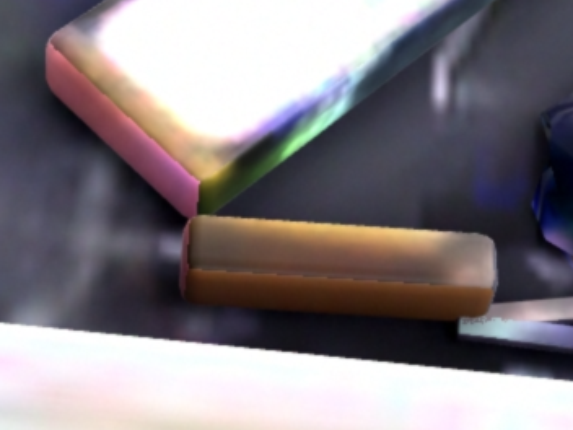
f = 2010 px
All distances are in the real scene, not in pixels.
As the crow flies, the point at [44, 5] to the point at [466, 140] is 4.2 inches.
The segment joining the point at [404, 38] and the point at [538, 150] has a length of 1.6 inches.
The straight-line distance between the point at [305, 103] and the point at [41, 276] is 2.8 inches.
From the lens, the point at [44, 5] is about 19.0 inches away.
From the lens, the point at [305, 103] is about 17.7 inches away.
The camera is separated from the point at [41, 276] by 17.3 inches.
